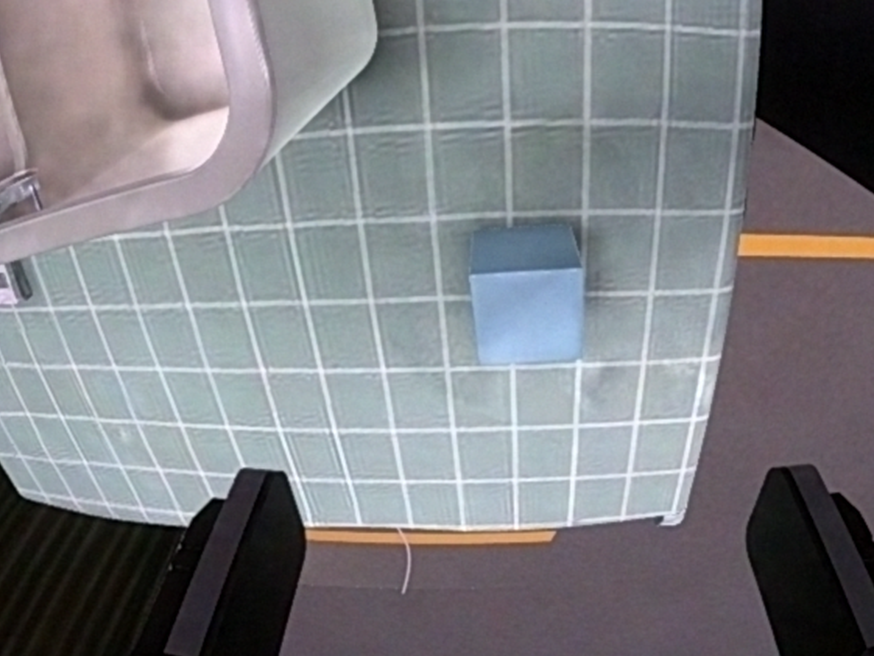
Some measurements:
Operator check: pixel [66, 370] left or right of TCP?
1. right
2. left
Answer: 2. left
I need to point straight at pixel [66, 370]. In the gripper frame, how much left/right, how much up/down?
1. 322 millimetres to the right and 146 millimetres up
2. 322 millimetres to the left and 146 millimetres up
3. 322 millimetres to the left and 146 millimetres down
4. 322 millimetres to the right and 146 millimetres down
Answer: 3. 322 millimetres to the left and 146 millimetres down
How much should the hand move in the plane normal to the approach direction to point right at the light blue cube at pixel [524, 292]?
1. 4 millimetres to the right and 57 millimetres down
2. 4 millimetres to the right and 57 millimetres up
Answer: 1. 4 millimetres to the right and 57 millimetres down
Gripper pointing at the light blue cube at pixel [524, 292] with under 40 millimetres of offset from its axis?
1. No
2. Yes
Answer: 1. No
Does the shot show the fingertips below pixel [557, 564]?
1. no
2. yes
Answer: 1. no
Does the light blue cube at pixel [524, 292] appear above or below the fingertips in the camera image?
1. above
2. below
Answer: 1. above
